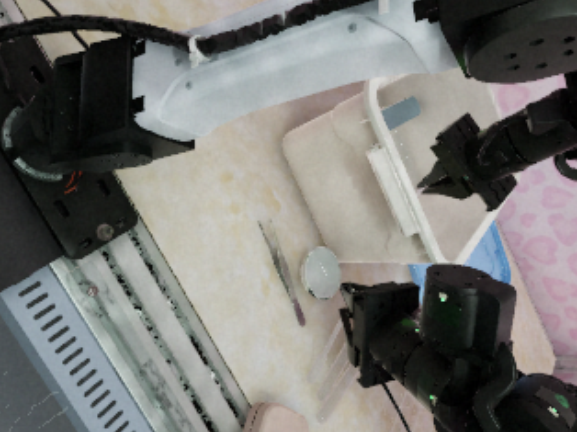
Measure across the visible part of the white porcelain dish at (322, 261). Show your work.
Real span ≈ 6.4 cm
Opposite edges: (320, 246), (320, 299)
Span in the image = 299 − 246 = 53 px
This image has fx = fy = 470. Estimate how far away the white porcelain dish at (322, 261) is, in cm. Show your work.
Distance = focal length × real span ÷ span in the image = 470 × 6.4 ÷ 53 = 56.8 cm
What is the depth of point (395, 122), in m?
0.71
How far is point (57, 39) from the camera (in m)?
0.44
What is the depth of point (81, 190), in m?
0.41
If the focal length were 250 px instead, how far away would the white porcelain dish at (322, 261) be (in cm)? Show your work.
Distance = focal length × real span ÷ span in the image = 250 × 6.4 ÷ 53 = 30.2 cm
